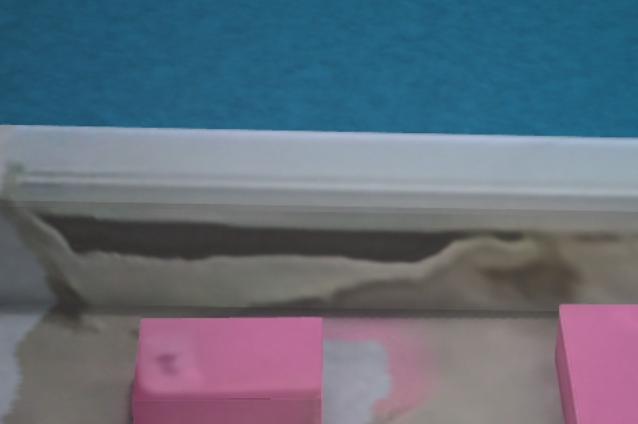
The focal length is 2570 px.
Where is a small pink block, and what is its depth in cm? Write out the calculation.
Location: (196, 394)
Opposite edges: (133, 390), (322, 390)
Span in pixels = 322 - 133 = 189 px
Actual span: about 6.2 cm
Distance = focal length * actual span / span in pixels = 2570 * 6.2 / 189 = 84.3 cm
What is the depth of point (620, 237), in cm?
91.8
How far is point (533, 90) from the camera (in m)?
2.18
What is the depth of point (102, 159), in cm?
91.7
